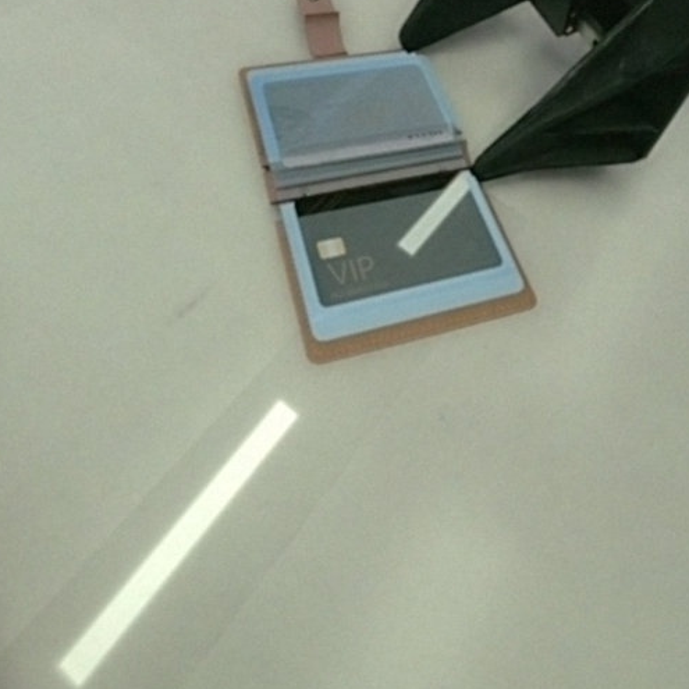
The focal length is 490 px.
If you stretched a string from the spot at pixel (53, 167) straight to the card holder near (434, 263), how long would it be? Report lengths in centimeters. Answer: 18.1 cm
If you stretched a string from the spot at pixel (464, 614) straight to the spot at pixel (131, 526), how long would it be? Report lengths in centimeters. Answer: 11.5 cm
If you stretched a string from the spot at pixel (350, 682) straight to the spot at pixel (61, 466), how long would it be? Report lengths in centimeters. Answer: 11.8 cm
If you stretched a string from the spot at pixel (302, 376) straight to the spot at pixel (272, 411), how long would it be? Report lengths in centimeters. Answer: 1.7 cm
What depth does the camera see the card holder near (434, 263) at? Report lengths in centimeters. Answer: 21.0 cm
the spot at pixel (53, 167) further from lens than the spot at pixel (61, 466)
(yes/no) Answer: yes
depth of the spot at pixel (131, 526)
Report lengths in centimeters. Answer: 18.3 cm
